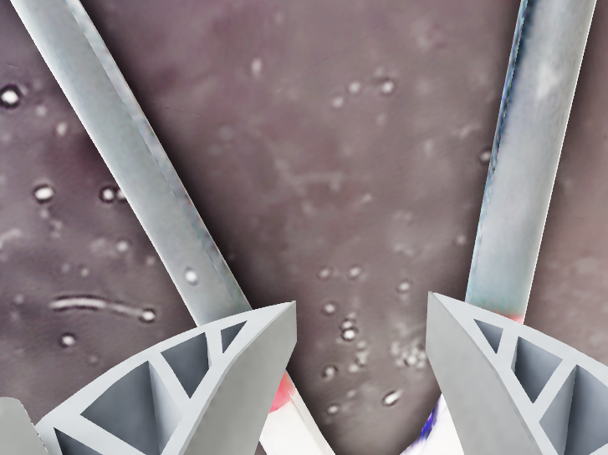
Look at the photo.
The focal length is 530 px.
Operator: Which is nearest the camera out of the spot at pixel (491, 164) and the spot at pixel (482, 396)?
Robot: the spot at pixel (482, 396)
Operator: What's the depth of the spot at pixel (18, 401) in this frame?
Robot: about 6.7 centimetres
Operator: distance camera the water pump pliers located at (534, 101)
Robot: about 9.9 centimetres
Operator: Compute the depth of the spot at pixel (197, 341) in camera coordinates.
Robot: about 10.1 centimetres
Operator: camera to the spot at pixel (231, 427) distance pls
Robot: about 8.7 centimetres
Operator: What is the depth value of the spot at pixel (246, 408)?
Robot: about 9.4 centimetres
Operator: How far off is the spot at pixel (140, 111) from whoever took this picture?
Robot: about 11.3 centimetres
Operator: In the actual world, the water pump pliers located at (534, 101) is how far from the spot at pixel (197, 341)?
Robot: about 7.9 centimetres
